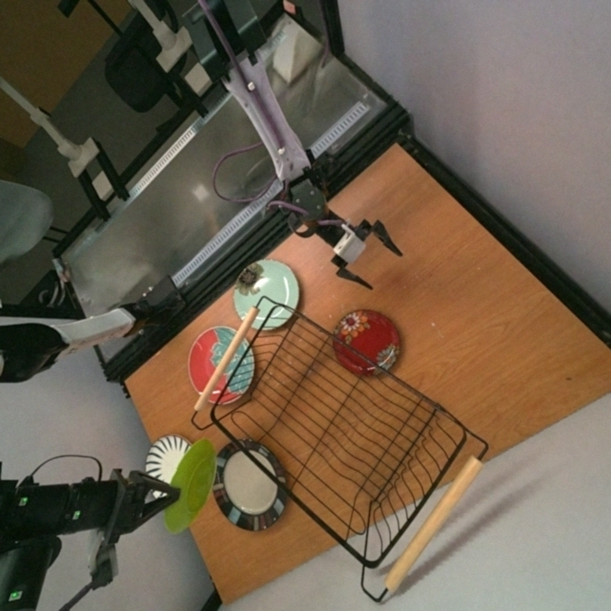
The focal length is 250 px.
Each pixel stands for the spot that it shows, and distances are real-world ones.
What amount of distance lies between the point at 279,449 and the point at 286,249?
545 mm

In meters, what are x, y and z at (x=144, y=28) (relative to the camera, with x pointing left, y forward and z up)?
(0.706, 1.104, 1.209)

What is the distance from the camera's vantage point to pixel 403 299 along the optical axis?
24.11 inches

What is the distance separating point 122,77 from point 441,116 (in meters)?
1.800

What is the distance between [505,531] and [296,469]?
43.0 centimetres

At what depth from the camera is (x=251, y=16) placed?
1.034ft

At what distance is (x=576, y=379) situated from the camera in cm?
50.3

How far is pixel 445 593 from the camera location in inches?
14.11

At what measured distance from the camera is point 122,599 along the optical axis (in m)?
0.583

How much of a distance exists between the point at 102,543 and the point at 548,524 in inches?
25.26

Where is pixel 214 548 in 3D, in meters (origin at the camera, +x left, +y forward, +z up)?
(0.252, 0.699, -0.671)

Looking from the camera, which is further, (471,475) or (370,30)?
(370,30)

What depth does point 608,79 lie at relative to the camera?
12.15 inches

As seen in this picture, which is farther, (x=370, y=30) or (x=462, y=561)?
(x=370, y=30)

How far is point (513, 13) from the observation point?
0.344m

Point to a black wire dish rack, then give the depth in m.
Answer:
(423, 533), 0.386 m

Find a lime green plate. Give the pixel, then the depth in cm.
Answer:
[192, 485], 46.4 cm

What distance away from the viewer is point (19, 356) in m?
0.421

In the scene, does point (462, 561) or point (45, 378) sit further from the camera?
point (45, 378)
